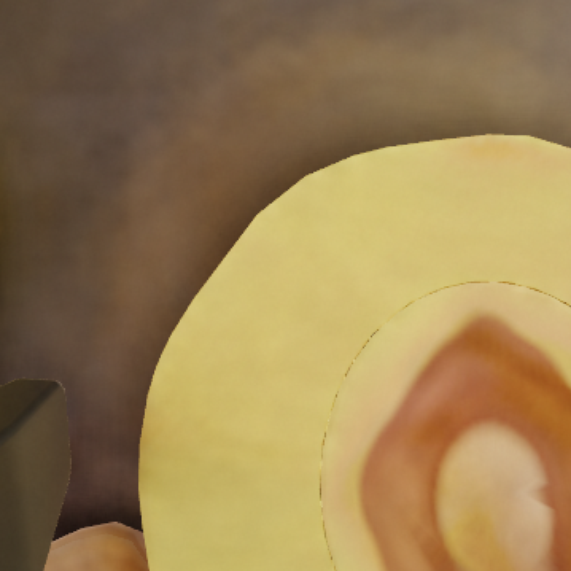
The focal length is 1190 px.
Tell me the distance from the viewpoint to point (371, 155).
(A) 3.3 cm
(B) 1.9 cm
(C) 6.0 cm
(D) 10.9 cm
D
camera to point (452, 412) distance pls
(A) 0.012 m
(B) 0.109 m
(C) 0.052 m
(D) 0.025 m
B
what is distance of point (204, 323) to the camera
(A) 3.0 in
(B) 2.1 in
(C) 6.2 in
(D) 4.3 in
D
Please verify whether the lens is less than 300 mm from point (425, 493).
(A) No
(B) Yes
B
